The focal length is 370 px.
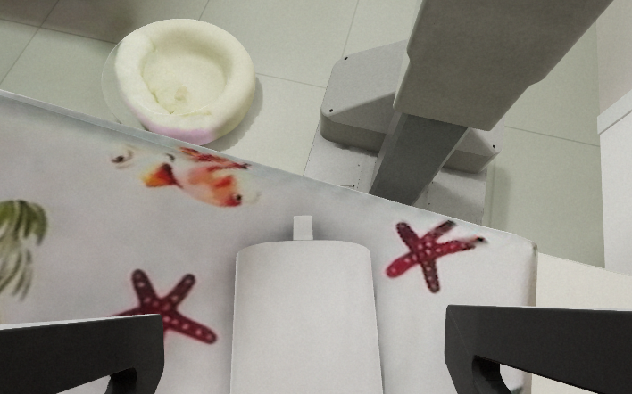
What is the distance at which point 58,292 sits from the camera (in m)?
0.129

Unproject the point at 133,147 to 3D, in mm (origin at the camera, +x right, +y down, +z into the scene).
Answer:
(-76, -20, 152)

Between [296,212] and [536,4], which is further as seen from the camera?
[536,4]

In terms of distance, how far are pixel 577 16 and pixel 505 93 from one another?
0.132 m

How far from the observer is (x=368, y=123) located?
97.0cm

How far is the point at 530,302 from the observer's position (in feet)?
0.435

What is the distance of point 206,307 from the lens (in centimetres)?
12.9

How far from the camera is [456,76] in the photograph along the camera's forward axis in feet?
1.714

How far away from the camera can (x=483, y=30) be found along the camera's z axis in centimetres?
44.9

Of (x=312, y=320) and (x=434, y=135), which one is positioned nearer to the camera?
(x=312, y=320)

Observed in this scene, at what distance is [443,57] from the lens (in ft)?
1.636

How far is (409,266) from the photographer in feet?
0.447

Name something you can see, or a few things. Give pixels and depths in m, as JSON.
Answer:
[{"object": "white battery cover", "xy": [294, 299], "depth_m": 0.115}]

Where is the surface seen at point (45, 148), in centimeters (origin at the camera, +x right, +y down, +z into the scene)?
(-11.1, -2.0, 15.0)

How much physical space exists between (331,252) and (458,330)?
0.049 m

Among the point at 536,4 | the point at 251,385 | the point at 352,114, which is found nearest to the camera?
the point at 251,385

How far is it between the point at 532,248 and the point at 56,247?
177 millimetres

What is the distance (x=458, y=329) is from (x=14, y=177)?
6.62 inches
